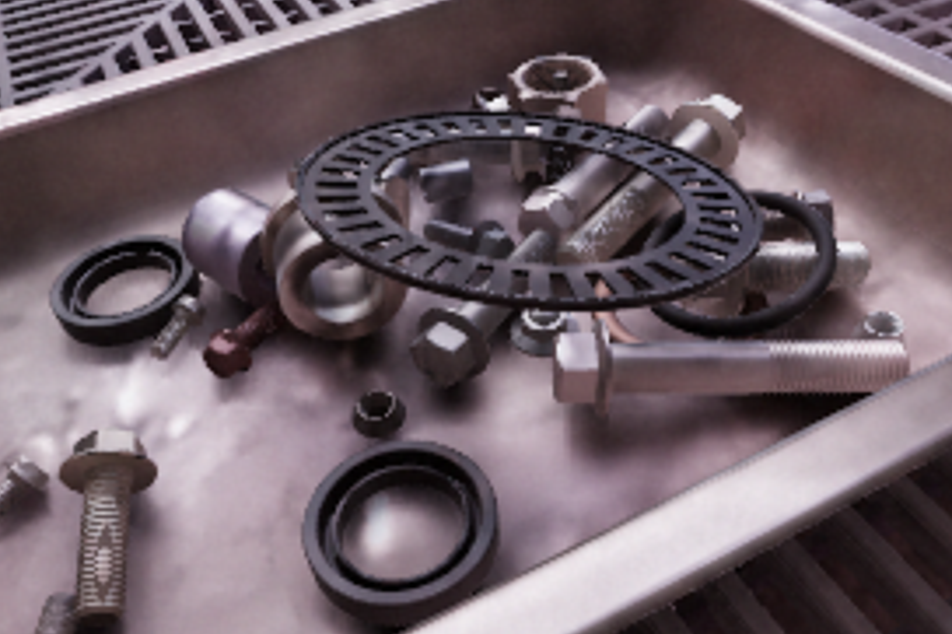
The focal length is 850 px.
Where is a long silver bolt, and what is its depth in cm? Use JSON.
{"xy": [575, 376], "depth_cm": 15.6}
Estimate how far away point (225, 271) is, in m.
0.187
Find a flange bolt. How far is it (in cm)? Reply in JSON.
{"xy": [96, 457], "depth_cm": 15.0}
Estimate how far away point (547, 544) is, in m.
0.148
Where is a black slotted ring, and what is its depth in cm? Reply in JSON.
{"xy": [383, 131], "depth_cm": 19.9}
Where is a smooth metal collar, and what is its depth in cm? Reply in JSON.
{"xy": [222, 225], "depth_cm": 18.8}
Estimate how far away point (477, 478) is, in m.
0.150
